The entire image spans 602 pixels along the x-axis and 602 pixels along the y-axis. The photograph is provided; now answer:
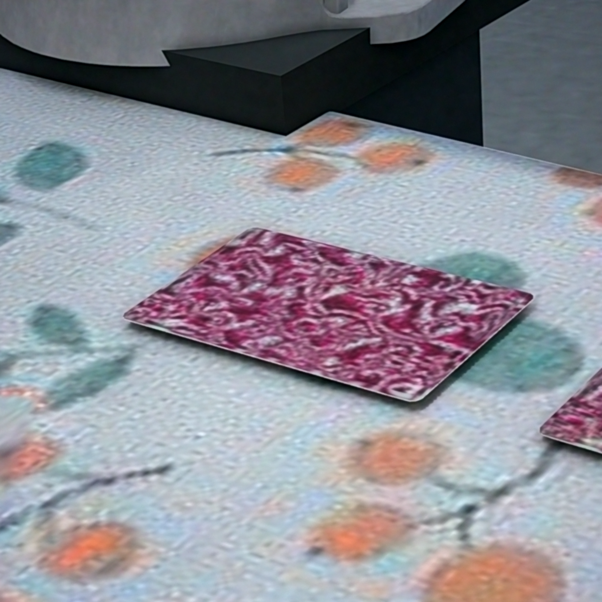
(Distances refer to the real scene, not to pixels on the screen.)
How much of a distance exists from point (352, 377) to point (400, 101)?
0.23 m

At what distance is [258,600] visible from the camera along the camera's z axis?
1.189 ft

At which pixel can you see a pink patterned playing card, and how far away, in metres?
[410,351], 0.435 metres

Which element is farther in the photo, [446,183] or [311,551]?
[446,183]

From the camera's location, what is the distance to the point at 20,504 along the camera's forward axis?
0.40 metres

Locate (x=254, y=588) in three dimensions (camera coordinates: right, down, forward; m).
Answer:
(-0.009, 0.057, 0.366)

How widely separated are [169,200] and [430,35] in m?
0.13

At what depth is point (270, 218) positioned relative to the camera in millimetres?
513

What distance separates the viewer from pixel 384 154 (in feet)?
1.79

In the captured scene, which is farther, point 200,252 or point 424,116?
point 424,116

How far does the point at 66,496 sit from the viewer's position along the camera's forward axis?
0.40 m

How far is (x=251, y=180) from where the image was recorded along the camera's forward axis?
53.6 cm

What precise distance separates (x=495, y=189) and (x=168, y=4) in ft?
0.42

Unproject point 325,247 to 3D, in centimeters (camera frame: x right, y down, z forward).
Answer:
(0.6, -1.4, 48.6)

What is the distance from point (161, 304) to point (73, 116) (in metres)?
0.14

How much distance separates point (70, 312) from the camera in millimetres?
474

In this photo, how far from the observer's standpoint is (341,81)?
1.899 ft
